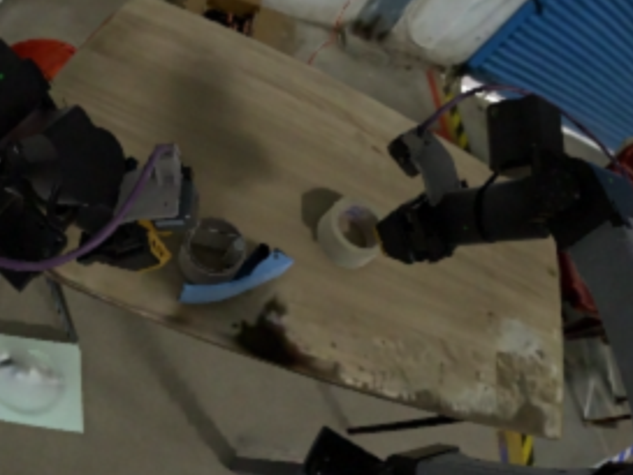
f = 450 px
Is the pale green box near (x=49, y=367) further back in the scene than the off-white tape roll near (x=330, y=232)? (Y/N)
Y
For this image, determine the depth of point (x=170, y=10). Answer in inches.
30.6 inches
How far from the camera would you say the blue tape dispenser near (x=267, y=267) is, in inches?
22.6 inches
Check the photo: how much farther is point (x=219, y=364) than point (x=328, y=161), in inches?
19.4 inches
